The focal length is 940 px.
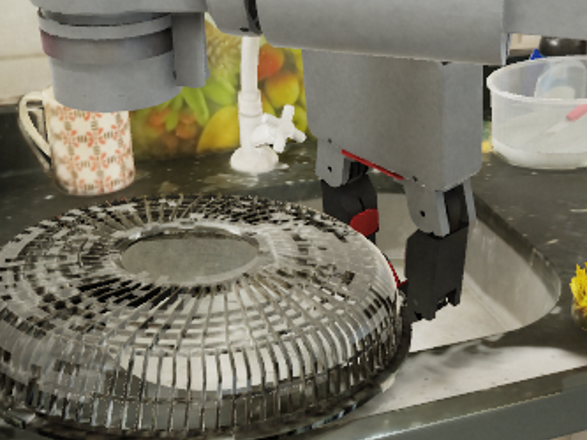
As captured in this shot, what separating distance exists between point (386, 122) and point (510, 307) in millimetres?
271

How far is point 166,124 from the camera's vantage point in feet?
3.50

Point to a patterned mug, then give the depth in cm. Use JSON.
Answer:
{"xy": [99, 166], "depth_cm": 99.0}

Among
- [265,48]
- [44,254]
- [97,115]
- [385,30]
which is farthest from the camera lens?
[265,48]

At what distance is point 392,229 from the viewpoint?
1.06m

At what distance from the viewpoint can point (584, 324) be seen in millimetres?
741

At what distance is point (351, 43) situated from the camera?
468mm

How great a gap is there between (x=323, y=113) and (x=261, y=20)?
0.37 meters

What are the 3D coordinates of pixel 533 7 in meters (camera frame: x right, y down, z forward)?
(0.111, -0.098, 0.426)

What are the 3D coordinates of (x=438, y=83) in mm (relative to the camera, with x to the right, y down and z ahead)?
(109, -103, 700)

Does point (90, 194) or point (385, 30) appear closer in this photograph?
point (385, 30)

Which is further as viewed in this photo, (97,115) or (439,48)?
(97,115)

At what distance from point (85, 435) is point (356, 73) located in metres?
0.36

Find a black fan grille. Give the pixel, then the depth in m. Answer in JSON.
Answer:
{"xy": [20, 275], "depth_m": 0.711}

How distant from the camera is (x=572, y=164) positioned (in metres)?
1.03

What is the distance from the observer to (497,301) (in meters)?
0.95

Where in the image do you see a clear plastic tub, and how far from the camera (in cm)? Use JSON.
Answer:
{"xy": [573, 131], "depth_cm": 100.4}

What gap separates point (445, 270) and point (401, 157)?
0.11m

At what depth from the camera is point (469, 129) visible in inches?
28.85

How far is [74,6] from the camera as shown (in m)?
0.49
